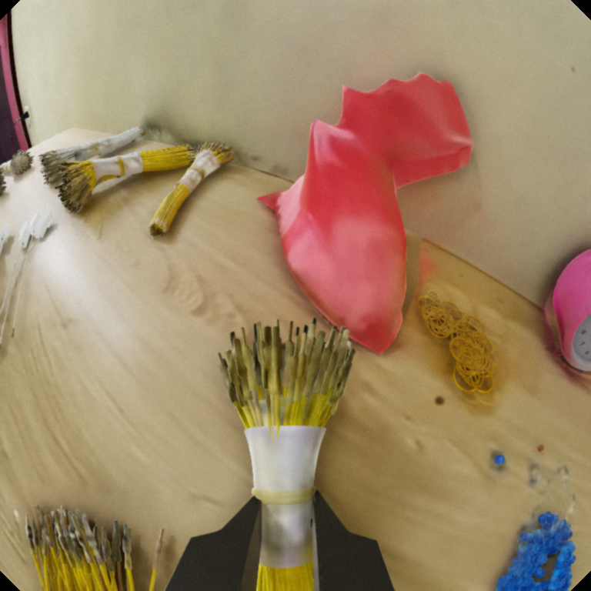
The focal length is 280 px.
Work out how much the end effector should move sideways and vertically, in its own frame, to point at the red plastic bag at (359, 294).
right by 3.4 centimetres, up by 6.7 centimetres

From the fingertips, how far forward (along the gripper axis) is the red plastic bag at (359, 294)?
approximately 5.5 centimetres

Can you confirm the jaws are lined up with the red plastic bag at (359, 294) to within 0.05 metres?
no

